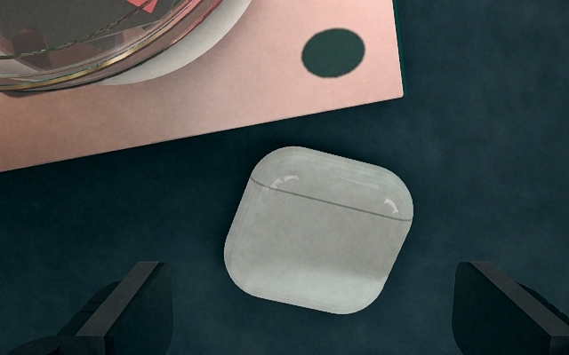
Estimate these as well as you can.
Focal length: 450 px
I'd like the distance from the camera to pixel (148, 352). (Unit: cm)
roughly 9.5 centimetres
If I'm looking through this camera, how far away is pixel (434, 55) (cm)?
roughly 14.7 centimetres
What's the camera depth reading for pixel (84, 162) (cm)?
roughly 15.5 centimetres
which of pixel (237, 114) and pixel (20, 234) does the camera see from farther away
pixel (20, 234)
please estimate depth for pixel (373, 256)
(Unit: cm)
roughly 13.8 centimetres
